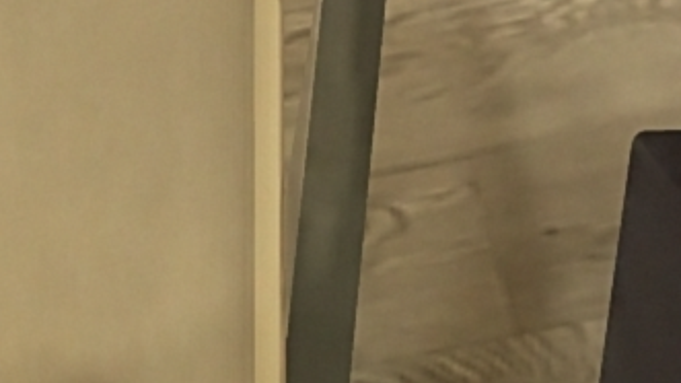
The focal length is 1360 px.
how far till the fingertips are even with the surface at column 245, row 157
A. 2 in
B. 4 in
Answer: B. 4 in
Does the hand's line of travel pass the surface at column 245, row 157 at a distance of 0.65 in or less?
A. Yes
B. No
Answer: B. No
